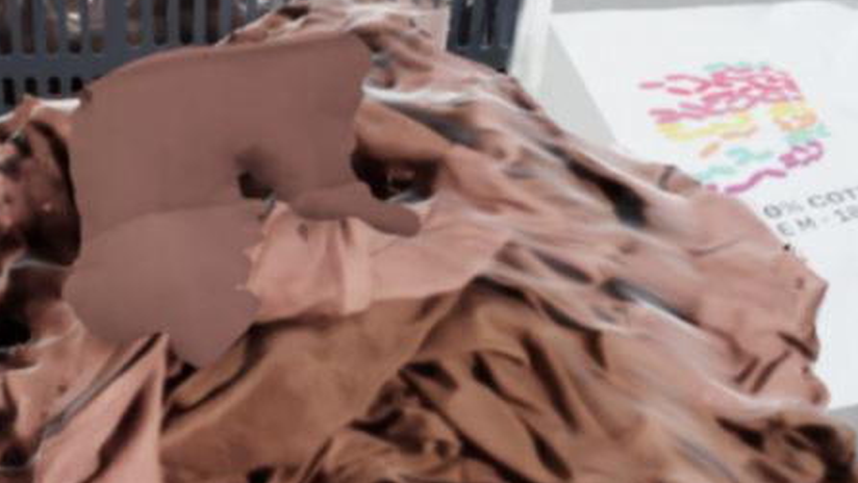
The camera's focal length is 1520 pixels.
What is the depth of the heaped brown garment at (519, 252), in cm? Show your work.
Actual size ≈ 13.6 cm
Opposite edges: (390, 167), (626, 323)
Size in pixels = √((626 − 390)² + (323 − 167)²) = 283 px
Depth = focal length × actual size ÷ size in pixels = 1520 × 13.6 ÷ 283 = 73.0 cm
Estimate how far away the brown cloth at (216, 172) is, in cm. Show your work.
Actual size ≈ 12.3 cm
Opposite edges: (181, 48), (257, 315)
Size in pixels = √((257 − 181)² + (315 − 48)²) = 278 px
Depth = focal length × actual size ÷ size in pixels = 1520 × 12.3 ÷ 278 = 67.3 cm
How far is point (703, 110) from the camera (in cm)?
168.8
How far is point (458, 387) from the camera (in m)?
0.646
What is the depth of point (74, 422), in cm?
61.0
